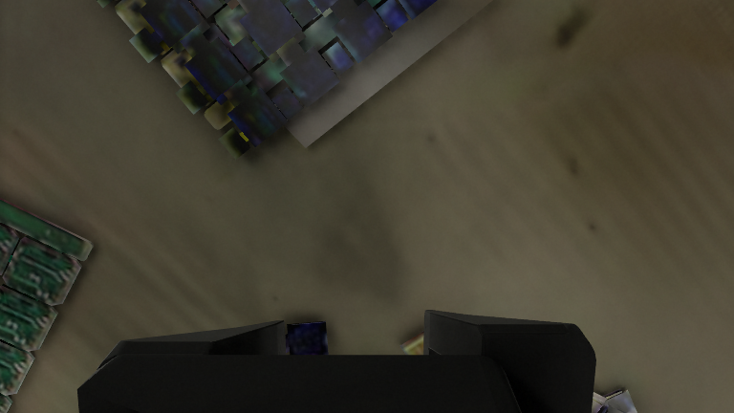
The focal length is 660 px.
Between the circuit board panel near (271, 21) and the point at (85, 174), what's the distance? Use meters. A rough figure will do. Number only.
0.07

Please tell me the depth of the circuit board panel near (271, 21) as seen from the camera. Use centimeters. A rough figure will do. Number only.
18

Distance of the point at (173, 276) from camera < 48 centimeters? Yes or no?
Yes.

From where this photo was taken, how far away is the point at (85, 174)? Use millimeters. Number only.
190

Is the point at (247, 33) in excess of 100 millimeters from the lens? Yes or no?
Yes.

